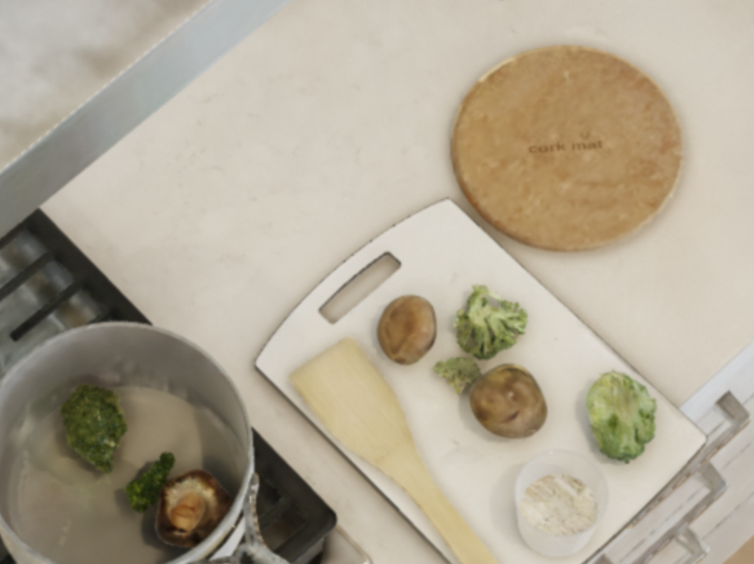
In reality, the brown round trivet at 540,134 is 0.19 m wide.
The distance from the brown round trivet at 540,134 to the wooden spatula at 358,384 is 0.27 m.
